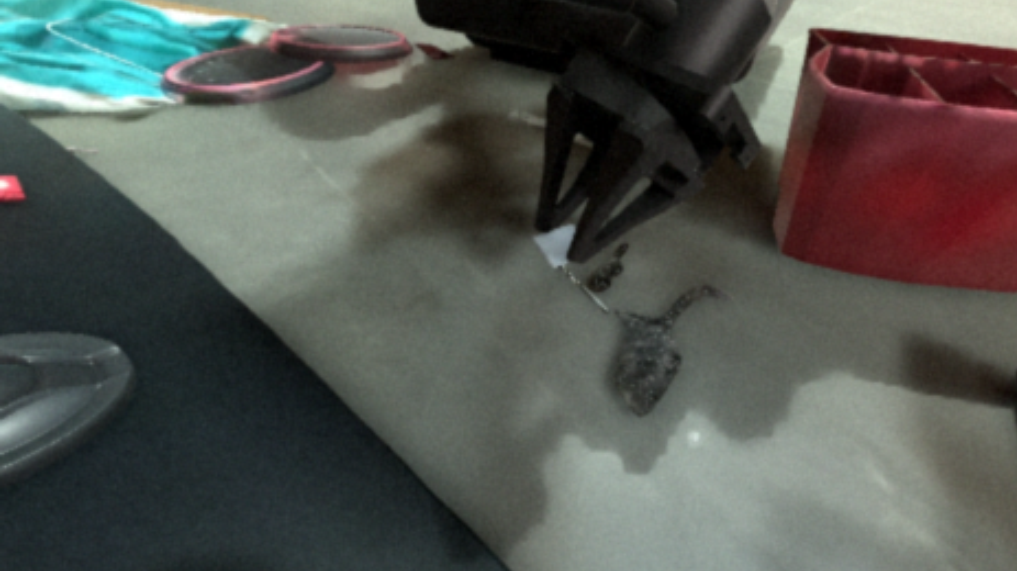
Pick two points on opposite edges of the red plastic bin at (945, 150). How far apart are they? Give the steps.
True span ≈ 17.7 cm
Edge pixels: (942, 285), (969, 44)
Apparent span = √((969 − 942)² + (285 − 44)²) = 243 px
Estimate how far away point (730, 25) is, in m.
0.162
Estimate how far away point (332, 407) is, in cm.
18.5
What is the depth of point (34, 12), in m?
0.581
